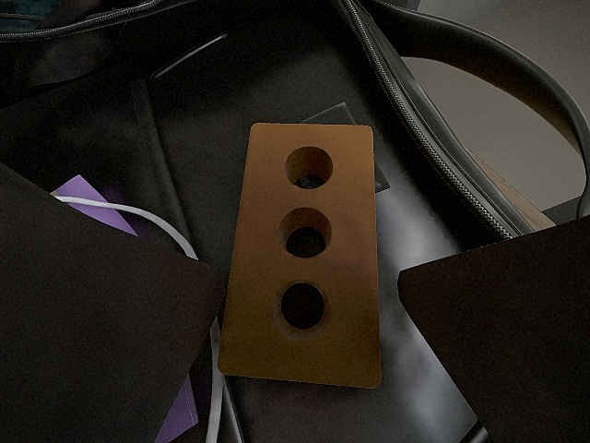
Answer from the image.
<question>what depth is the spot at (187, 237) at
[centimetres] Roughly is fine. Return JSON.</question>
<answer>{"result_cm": 13}</answer>
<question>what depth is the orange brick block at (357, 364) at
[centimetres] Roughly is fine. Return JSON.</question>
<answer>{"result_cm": 7}</answer>
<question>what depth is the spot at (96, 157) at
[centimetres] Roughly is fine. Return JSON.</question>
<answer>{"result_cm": 15}</answer>
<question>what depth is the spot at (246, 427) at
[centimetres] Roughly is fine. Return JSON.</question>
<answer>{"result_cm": 9}</answer>
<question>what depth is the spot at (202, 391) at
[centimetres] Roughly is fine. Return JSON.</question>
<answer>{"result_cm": 10}</answer>
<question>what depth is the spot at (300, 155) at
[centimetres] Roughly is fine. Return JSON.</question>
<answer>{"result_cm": 10}</answer>
